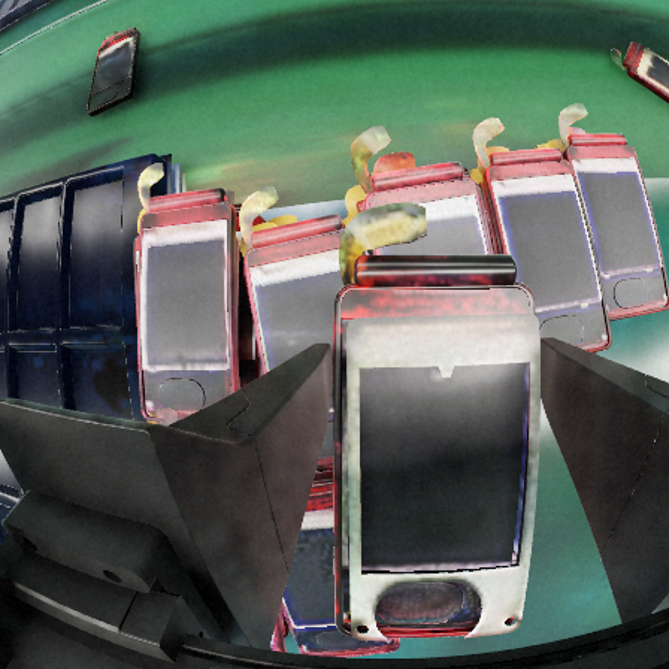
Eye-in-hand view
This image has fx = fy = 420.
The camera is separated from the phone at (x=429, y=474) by four inches.
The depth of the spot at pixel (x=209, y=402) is seven inches.
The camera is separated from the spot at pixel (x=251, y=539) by two inches.
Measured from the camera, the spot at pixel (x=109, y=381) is ten inches away.
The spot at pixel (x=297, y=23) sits twelve inches from the camera.
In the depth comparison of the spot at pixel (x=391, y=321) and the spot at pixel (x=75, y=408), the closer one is the spot at pixel (x=391, y=321).
